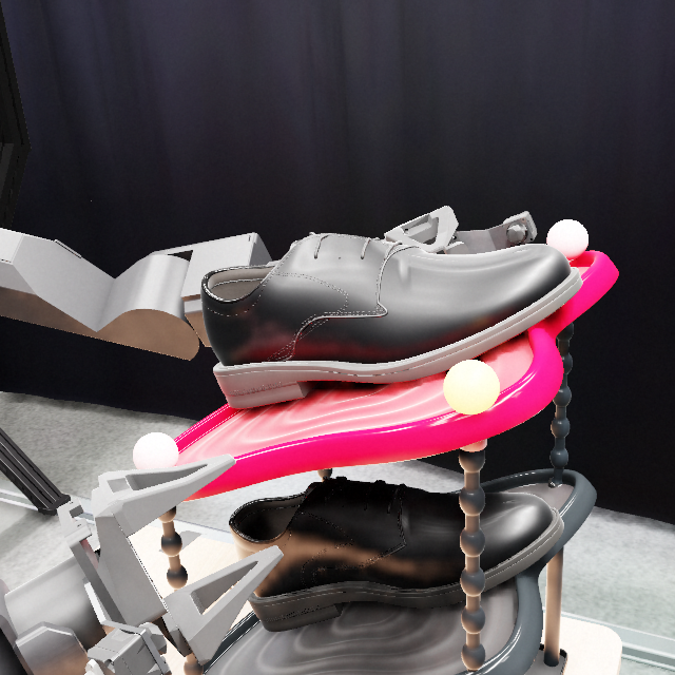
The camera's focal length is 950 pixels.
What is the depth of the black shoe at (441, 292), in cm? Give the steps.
True size ≈ 27.1 cm
Opposite edges: (206, 332), (578, 270)
Size in pixels = √((578 − 206)² + (332 − 270)²) = 377 px
Depth = focal length × true size / size in pixels = 950 × 27.1 / 377 = 68.3 cm
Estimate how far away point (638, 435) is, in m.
2.07
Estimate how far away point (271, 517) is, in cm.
83.9
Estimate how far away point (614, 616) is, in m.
1.93
